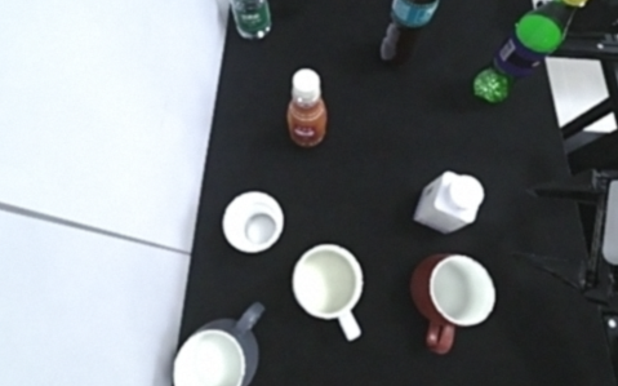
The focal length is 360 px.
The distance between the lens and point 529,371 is 512 mm.
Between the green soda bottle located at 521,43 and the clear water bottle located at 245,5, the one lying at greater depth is the clear water bottle.
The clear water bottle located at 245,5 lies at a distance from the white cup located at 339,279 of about 447 mm.
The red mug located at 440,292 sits 531 mm from the camera.
